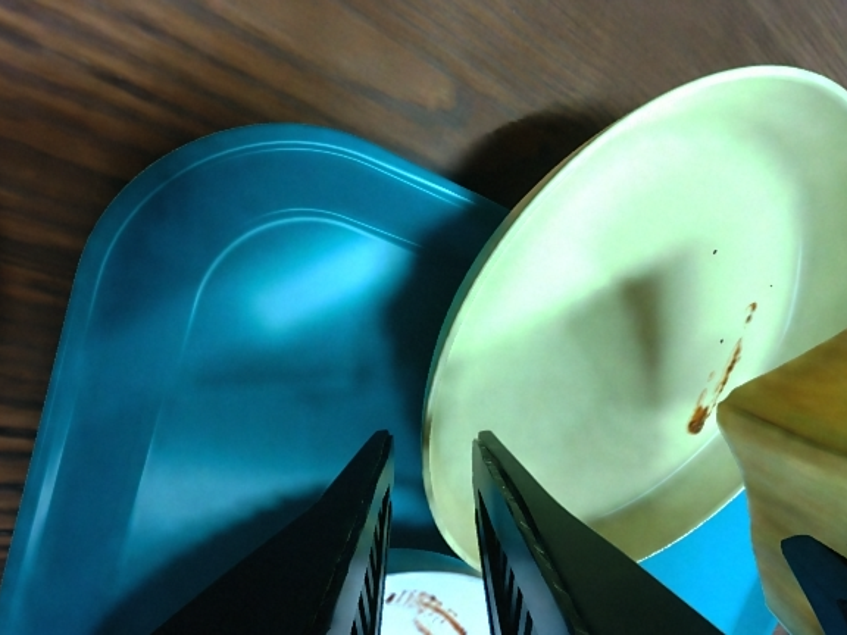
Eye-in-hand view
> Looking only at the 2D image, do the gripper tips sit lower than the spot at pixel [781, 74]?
yes
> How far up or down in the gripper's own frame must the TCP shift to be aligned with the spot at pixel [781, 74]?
up 89 mm
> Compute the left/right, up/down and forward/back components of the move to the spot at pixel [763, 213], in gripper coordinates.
right 122 mm, up 52 mm, forward 63 mm
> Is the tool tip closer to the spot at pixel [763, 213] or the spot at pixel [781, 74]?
the spot at pixel [781, 74]
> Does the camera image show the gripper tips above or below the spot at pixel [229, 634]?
above
